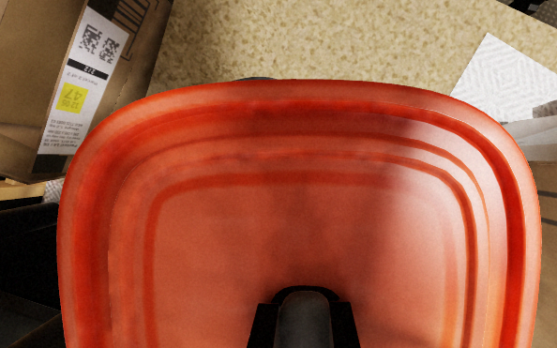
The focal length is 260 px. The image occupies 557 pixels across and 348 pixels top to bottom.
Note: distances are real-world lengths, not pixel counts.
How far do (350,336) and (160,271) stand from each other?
0.219 feet

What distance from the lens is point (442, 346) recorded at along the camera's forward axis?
0.267 ft

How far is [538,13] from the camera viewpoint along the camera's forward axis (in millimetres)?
1041

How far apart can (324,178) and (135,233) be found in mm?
67

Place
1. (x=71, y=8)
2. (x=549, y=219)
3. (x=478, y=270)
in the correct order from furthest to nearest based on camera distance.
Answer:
(x=71, y=8) → (x=549, y=219) → (x=478, y=270)

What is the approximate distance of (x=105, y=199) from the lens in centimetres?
9.3

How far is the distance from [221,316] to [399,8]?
1.272 ft

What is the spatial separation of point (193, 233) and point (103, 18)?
302 mm

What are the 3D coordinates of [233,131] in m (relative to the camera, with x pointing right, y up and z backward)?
(-0.014, 0.013, -0.087)

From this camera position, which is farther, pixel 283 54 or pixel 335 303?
pixel 283 54

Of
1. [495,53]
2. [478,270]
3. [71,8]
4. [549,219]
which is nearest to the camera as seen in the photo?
[478,270]

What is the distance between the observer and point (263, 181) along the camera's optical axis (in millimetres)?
86

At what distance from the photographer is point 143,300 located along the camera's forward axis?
94mm

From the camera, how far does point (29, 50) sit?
1.339ft

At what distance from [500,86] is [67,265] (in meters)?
0.446

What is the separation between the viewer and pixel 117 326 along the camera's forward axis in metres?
0.093

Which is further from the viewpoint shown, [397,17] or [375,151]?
[397,17]

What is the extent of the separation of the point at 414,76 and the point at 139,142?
34.6 centimetres

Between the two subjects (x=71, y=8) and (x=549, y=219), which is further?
(x=71, y=8)

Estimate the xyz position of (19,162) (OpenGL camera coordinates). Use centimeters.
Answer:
(-29.1, 1.0, -33.1)

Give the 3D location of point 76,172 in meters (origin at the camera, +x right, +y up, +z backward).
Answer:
(-0.062, 0.000, -0.089)

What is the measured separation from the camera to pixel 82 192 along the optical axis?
3.53 inches

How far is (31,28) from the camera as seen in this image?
398 millimetres
